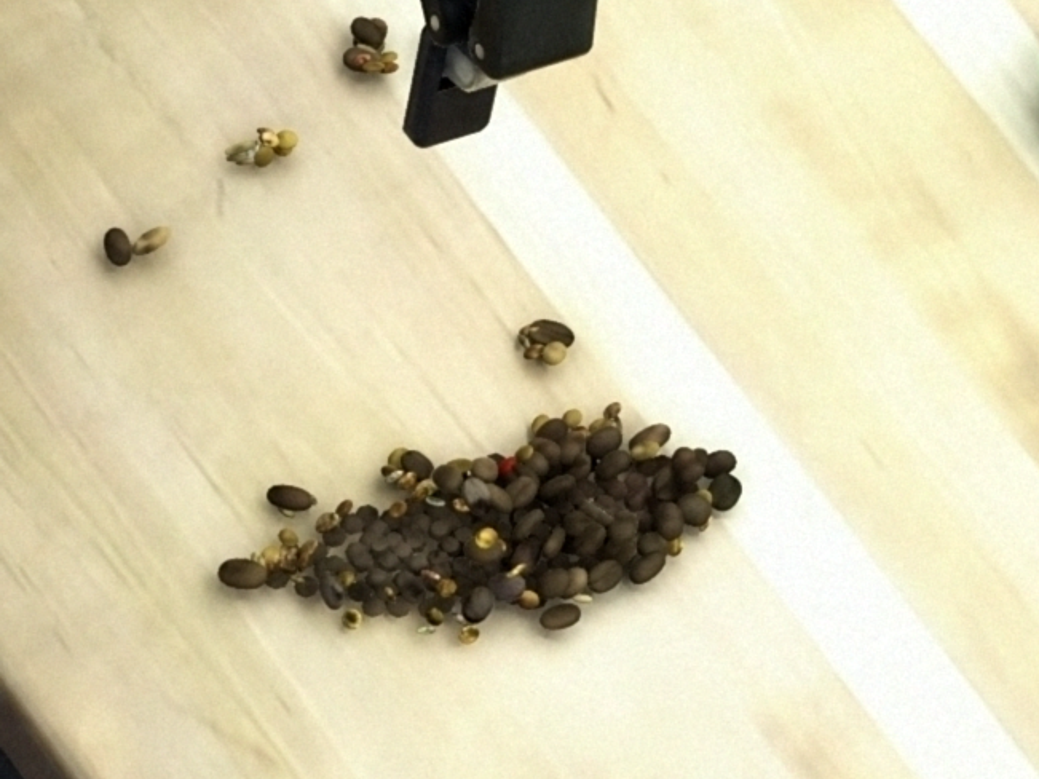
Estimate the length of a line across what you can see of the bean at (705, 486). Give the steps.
Real span: about 2.1 cm
Opposite edges: (672, 456), (731, 509)
Apparent span = sqrt((731 - 672)^2 + (509 - 456)^2) = 79 px
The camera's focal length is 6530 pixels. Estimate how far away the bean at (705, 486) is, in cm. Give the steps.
Depth = focal length * real span / apparent span = 6530 * 2.1 / 79 = 173.6 cm
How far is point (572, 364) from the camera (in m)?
1.698
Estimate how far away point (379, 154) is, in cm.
171.9
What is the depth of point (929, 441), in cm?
170.3
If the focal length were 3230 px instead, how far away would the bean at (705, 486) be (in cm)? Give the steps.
Depth = focal length * real span / apparent span = 3230 * 2.1 / 79 = 85.9 cm
